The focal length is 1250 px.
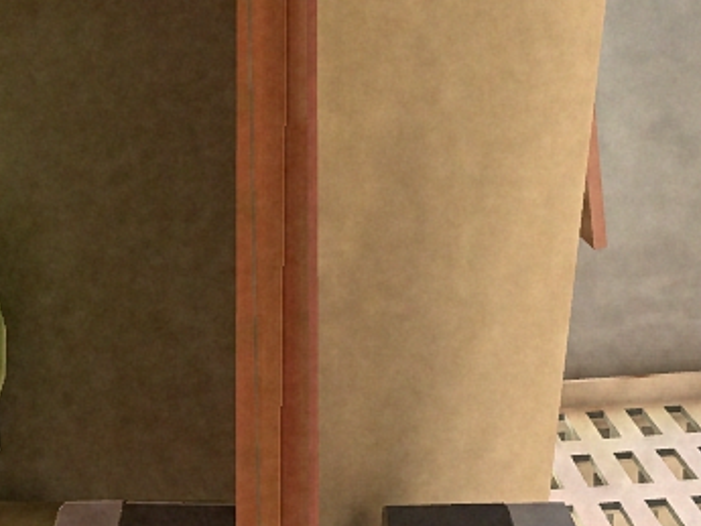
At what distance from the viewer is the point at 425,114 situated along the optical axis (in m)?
0.100

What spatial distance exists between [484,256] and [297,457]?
0.041m

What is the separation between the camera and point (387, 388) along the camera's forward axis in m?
0.103

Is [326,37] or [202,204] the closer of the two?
[326,37]

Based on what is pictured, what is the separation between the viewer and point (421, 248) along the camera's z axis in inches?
4.13

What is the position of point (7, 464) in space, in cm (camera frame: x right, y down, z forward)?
(-7.9, 4.6, 28.3)

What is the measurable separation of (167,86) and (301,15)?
18.3 centimetres

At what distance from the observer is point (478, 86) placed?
0.365 feet

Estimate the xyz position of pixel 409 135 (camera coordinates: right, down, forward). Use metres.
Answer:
(0.005, -0.010, 0.098)

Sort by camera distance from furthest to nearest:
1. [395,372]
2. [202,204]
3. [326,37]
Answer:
[202,204], [395,372], [326,37]

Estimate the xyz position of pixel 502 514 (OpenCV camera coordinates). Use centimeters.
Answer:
(1.2, 2.0, 9.9)

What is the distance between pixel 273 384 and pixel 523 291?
0.055 meters

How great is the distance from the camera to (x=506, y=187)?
12.6cm

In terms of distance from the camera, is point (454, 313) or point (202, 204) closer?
point (454, 313)

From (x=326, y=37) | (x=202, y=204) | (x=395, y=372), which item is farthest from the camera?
(x=202, y=204)

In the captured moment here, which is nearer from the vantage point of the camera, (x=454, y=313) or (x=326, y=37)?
(x=326, y=37)

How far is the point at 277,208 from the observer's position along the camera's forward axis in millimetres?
86

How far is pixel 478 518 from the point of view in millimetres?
99

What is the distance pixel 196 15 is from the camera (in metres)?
0.251

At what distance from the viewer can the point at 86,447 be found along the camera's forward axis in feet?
0.930

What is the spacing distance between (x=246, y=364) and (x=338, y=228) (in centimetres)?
1.1

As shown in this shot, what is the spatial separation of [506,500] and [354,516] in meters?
0.053

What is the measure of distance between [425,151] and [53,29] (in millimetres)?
167
